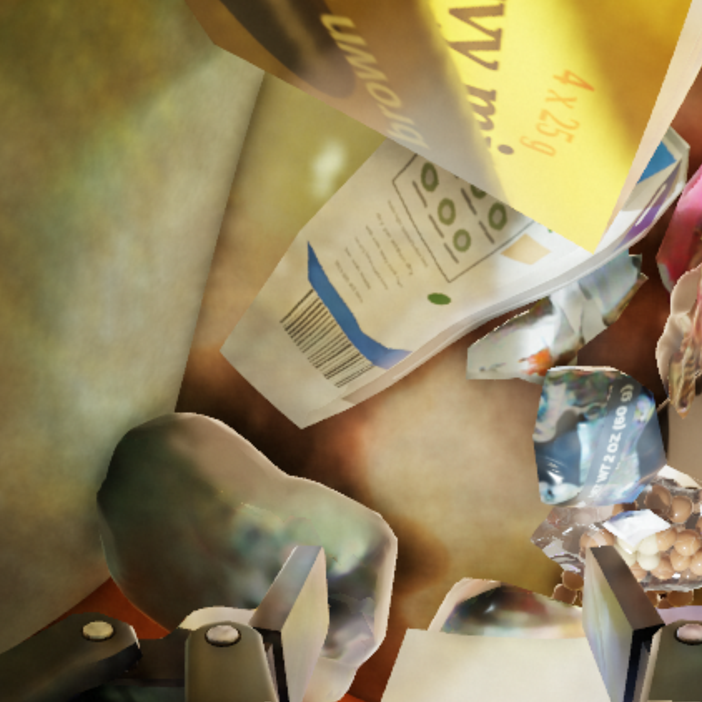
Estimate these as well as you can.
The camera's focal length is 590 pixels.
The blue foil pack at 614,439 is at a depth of 168 millimetres.
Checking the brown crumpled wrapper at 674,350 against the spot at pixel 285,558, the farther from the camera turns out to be the spot at pixel 285,558.
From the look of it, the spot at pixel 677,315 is 154 millimetres from the camera.
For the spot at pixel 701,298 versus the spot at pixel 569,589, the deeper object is the spot at pixel 569,589.
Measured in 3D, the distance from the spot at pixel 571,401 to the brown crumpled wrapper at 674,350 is 35 millimetres.
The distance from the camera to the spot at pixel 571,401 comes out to 168 millimetres.
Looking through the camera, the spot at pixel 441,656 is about 191 millimetres away.
